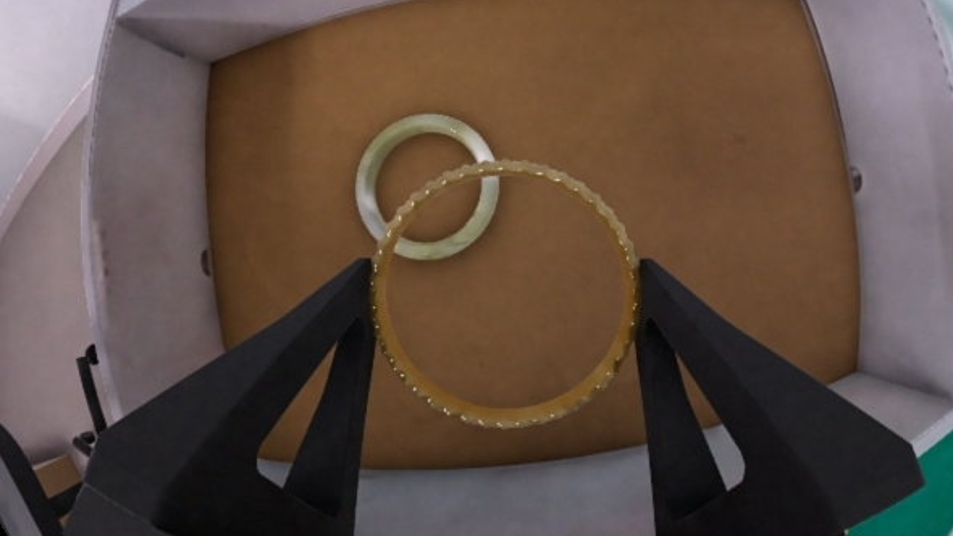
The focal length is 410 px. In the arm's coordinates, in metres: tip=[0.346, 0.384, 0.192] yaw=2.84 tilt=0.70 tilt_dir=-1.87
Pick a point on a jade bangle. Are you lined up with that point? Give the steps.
Jade bangle: at (441, 123)
Going straight down, the gripper lands at: (512, 254)
Error right in the image ≈ -0.037 m
Error up in the image ≈ 0.070 m
Image right, in the arm's axes = (cos(yaw), sin(yaw)) = (cos(2.84), sin(2.84)) = (-0.955, 0.297)
Image up, in the arm's axes = (-sin(yaw), cos(yaw)) = (-0.297, -0.955)
Move = error right × image right + error up × image up = -0.037 × (-0.955, 0.297) + 0.070 × (-0.297, -0.955) = (0.015, -0.078) m
Goal = tip + move = (0.346, 0.384) + (0.015, -0.078) = (0.361, 0.306) m
Distance to move = √(0.015² + (-0.078)²) = 0.079 m
Lined up (within 0.02 m)? 0.079 ≥ 0.02, so no
